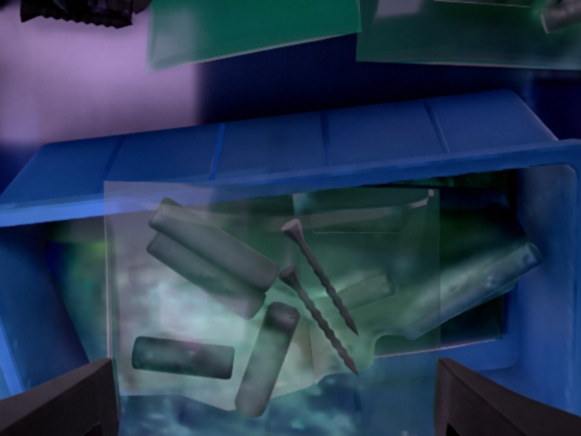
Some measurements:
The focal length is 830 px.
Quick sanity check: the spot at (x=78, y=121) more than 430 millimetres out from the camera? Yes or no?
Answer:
no
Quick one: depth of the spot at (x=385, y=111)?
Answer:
214 millimetres
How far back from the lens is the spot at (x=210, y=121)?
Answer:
224 millimetres
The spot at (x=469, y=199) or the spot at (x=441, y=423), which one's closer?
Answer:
the spot at (x=441, y=423)
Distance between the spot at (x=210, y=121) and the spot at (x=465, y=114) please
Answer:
67 millimetres
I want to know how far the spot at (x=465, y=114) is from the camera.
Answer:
206 millimetres
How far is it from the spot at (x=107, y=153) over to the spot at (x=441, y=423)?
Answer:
109 millimetres
